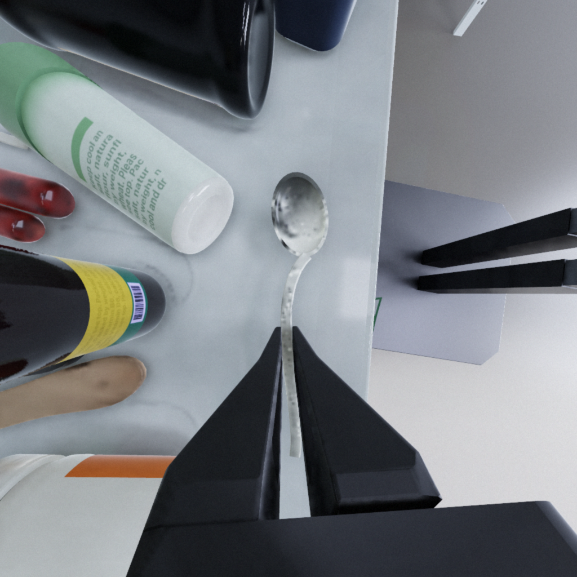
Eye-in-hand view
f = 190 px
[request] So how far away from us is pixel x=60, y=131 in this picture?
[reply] 9.4 centimetres
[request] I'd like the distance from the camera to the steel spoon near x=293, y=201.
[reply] 11.3 centimetres
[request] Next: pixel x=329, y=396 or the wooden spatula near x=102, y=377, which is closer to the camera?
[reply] pixel x=329, y=396
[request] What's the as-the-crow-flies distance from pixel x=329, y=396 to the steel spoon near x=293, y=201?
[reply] 10.1 centimetres
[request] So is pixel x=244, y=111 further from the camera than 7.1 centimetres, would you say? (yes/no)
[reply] yes
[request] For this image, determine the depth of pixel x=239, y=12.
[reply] 9.3 centimetres
